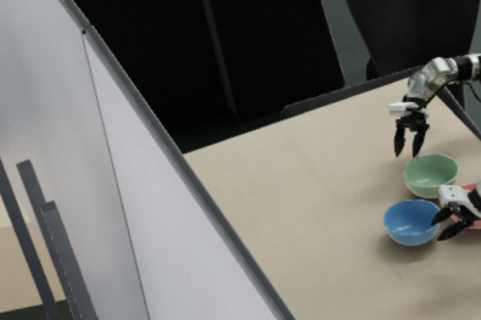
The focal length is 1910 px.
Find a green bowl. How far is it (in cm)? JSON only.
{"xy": [429, 177], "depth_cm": 454.1}
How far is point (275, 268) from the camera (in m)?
4.342
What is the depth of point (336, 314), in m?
4.192
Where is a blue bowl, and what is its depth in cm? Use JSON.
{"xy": [406, 226], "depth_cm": 440.1}
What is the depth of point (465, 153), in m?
4.619
